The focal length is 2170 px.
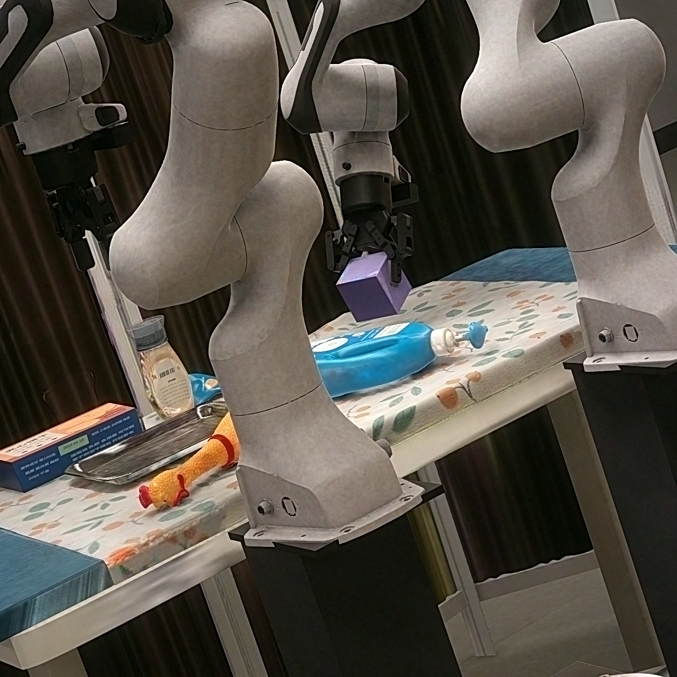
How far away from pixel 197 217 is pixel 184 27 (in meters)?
0.216

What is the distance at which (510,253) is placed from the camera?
3.470 metres

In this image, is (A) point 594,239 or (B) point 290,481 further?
(A) point 594,239

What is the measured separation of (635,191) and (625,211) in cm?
2.8

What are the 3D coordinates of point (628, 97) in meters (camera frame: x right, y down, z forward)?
(0.343, -0.285, 2.565)

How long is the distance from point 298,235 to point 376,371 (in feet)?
1.742

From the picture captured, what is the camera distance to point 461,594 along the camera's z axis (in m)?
3.809

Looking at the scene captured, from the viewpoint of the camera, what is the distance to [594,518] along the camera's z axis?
3.274 m

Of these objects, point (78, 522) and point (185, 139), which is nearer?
point (185, 139)

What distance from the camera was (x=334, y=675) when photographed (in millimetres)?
2402

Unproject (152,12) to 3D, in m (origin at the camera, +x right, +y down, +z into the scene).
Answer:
(-0.183, -0.320, 2.133)

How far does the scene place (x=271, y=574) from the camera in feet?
7.994

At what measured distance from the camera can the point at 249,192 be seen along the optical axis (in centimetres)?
234.5

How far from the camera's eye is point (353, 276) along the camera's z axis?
312.7 centimetres

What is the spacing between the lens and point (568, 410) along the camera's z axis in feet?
10.550

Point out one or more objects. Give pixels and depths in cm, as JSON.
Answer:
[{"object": "steel tray", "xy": [200, 429], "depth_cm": 300.3}, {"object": "blue pump bottle", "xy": [346, 357], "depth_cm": 291.7}, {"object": "purple cube", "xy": [367, 286], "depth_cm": 311.1}, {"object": "yellow rubber chicken", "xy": [172, 490], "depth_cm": 266.8}, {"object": "beige bottle", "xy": [177, 399], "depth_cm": 310.2}]

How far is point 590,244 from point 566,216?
1.78 inches

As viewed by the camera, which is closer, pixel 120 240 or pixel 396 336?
pixel 120 240
